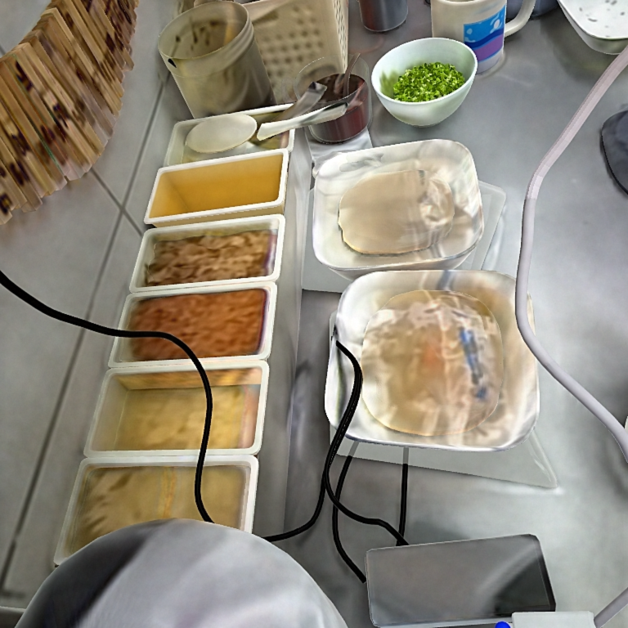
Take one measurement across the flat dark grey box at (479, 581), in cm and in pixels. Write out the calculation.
Physical size ≈ 10.4 cm
Endpoints: (368, 592), (548, 575)
Size in the image = √((548 − 368)² + (592 − 575)²) = 181 px
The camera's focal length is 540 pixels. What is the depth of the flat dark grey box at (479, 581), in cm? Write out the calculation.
Distance = focal length × physical size / size in the image = 540 × 10.4 / 181 = 31.0 cm
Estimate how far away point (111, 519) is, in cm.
37.0
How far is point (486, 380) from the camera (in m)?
0.388
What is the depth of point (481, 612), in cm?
30.5
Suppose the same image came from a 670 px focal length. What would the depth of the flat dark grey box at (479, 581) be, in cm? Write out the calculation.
Distance = focal length × physical size / size in the image = 670 × 10.4 / 181 = 38.5 cm
